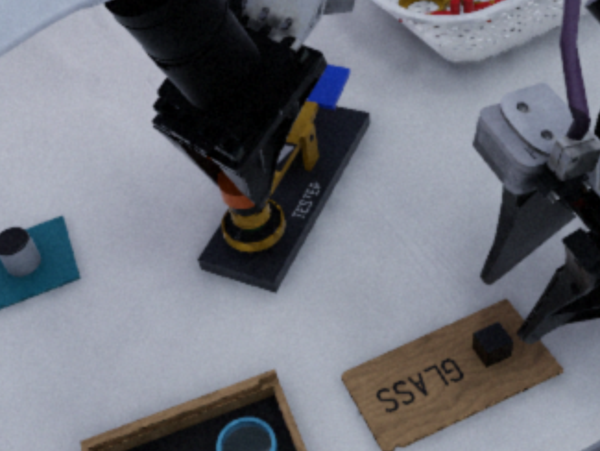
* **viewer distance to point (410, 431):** 0.552 metres.
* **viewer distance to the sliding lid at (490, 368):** 0.576 metres.
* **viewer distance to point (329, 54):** 0.827 metres.
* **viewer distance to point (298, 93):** 0.539 metres.
